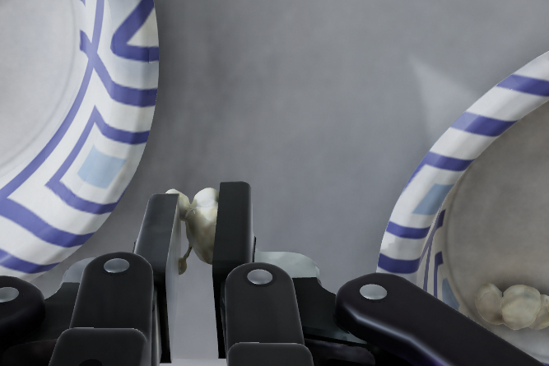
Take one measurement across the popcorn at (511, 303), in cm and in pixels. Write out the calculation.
Actual span ≈ 1.4 cm
Edges: (510, 328), (513, 285)
Span in pixels = √((513 - 510)² + (328 - 285)²) = 43 px
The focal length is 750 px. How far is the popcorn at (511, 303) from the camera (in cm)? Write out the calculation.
Depth = focal length × actual span / span in pixels = 750 × 1.4 / 43 = 24.4 cm
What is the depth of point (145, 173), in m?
0.23
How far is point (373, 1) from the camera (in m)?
0.20
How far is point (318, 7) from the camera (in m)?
0.21
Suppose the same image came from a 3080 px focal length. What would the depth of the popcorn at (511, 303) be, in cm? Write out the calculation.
Depth = focal length × actual span / span in pixels = 3080 × 1.4 / 43 = 100.3 cm
